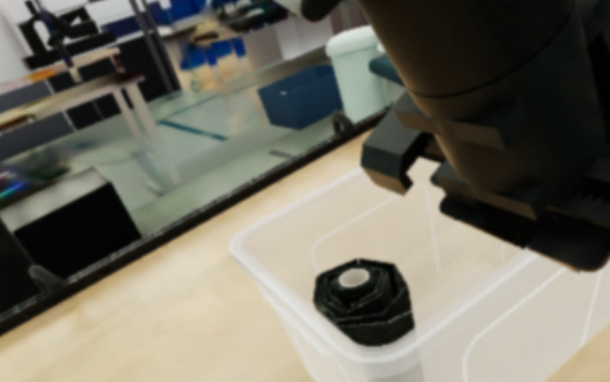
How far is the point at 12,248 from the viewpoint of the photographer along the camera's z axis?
0.97 m

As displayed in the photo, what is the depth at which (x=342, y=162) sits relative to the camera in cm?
78.3

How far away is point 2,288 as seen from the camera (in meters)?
0.95

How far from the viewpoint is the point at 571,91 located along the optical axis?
145mm

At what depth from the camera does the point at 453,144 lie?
16.5 centimetres

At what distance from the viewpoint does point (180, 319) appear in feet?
1.63

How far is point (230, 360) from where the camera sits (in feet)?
1.37

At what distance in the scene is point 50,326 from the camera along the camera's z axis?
56.0 centimetres

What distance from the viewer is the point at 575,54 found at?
14.1cm
